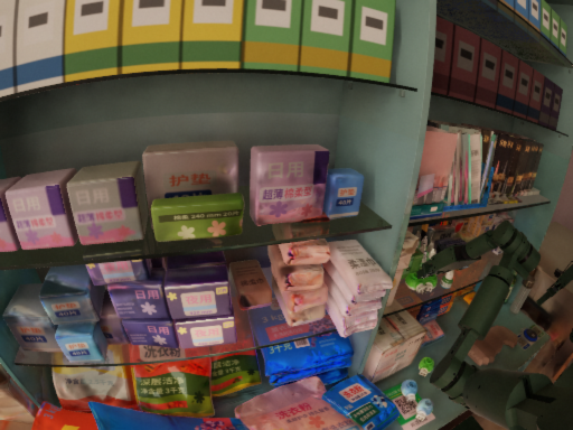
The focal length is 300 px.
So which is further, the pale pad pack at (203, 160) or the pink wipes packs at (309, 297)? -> pink wipes packs
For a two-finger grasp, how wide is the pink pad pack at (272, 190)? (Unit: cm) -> 15.5
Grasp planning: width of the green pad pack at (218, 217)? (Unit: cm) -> 7.7
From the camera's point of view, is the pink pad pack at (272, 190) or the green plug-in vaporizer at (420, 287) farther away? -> green plug-in vaporizer
